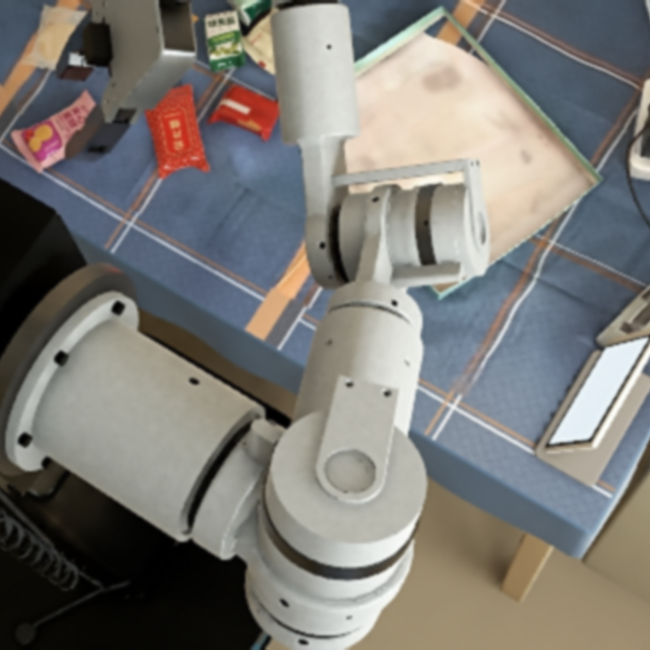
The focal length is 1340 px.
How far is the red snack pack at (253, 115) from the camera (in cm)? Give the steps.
Real size: about 7.3 cm
Endpoints: (218, 103), (274, 123)
Apparent size = sqrt((274 - 218)^2 + (123 - 103)^2) = 59 px
Distance from the camera = focal length * real size / apparent size = 1340 * 7.3 / 59 = 165.8 cm
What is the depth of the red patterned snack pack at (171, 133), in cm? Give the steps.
Real size: about 5.7 cm
Endpoints: (152, 138), (198, 127)
Apparent size = sqrt((198 - 152)^2 + (138 - 127)^2) = 47 px
Distance from the camera = focal length * real size / apparent size = 1340 * 5.7 / 47 = 162.5 cm
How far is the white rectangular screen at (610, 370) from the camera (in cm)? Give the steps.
Real size: about 7.2 cm
Endpoints: (588, 358), (647, 391)
Apparent size = sqrt((647 - 588)^2 + (391 - 358)^2) = 68 px
Distance from the camera = focal length * real size / apparent size = 1340 * 7.2 / 68 = 141.9 cm
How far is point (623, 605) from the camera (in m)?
2.104
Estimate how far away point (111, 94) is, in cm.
142.8
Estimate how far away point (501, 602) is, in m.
2.126
